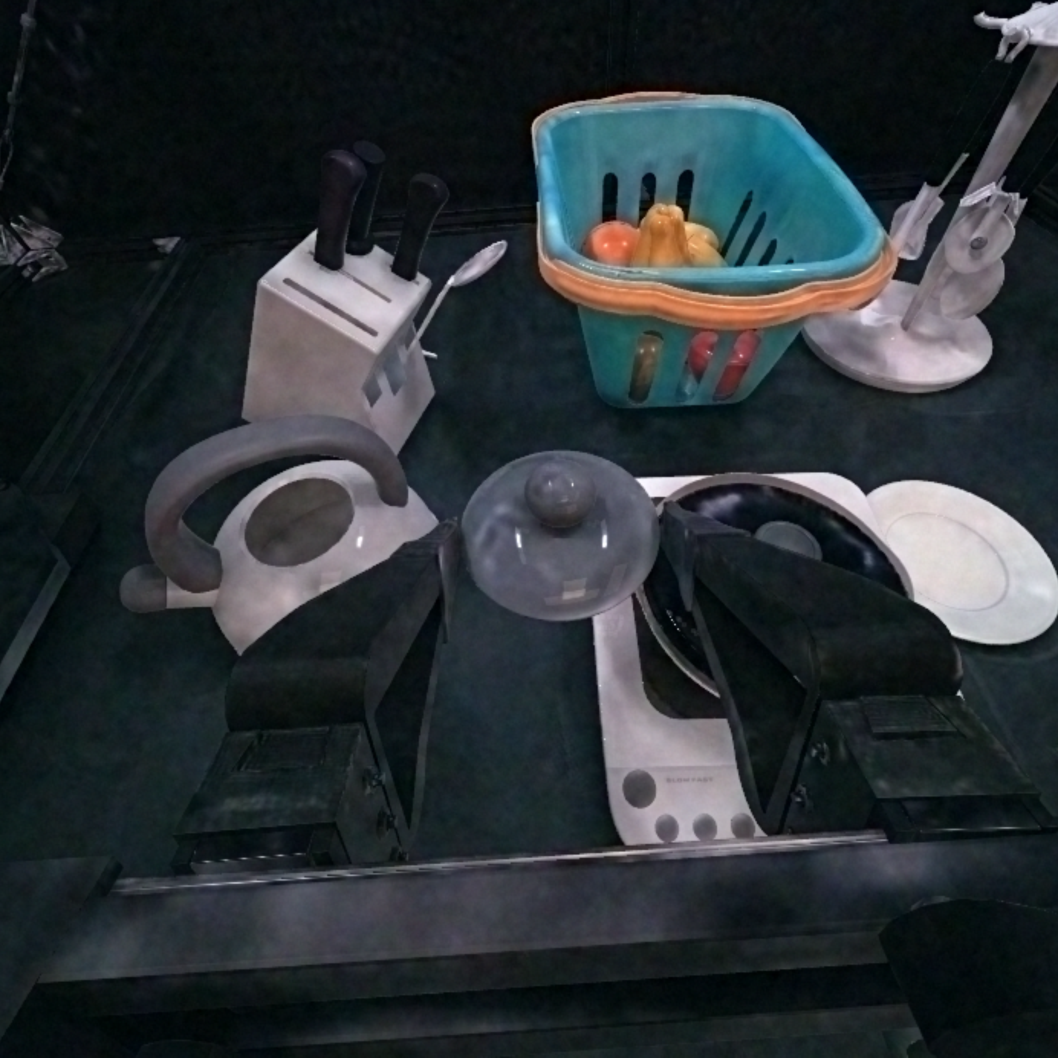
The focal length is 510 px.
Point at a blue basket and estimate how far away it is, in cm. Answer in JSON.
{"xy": [743, 149], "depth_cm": 39.7}
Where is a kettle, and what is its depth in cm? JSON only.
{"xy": [329, 543], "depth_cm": 30.7}
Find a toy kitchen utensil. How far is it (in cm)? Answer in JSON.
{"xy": [989, 240], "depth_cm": 31.3}
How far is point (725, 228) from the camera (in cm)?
43.0
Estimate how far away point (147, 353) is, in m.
0.42
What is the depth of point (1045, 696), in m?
0.24
